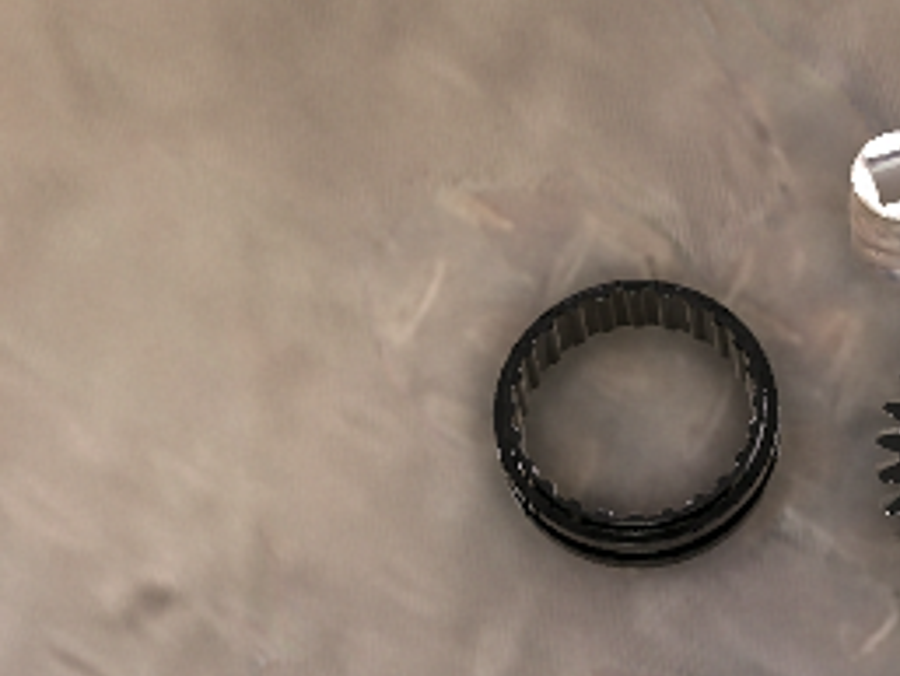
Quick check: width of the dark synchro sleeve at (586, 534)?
6.6 centimeters
